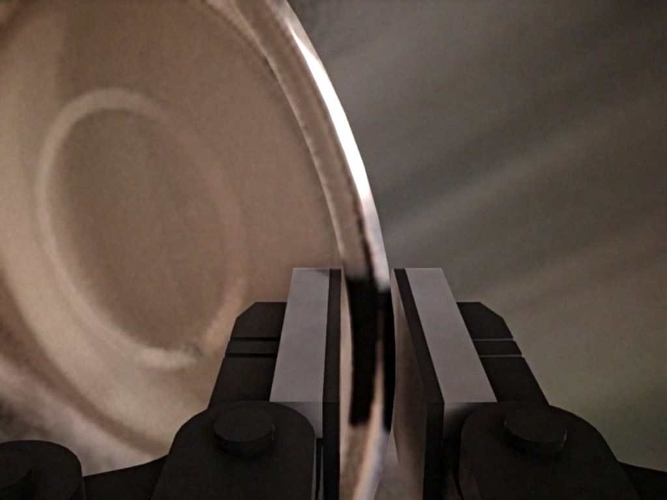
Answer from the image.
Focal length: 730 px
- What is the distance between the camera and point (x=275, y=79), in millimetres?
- 126 millimetres
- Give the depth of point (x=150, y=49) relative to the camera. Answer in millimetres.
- 140 millimetres
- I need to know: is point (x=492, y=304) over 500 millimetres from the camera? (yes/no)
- No
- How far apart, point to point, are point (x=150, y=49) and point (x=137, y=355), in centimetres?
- 6.9 centimetres
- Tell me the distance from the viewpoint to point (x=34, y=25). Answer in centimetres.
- 15.5 centimetres
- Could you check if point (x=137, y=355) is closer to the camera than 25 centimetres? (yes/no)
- Yes
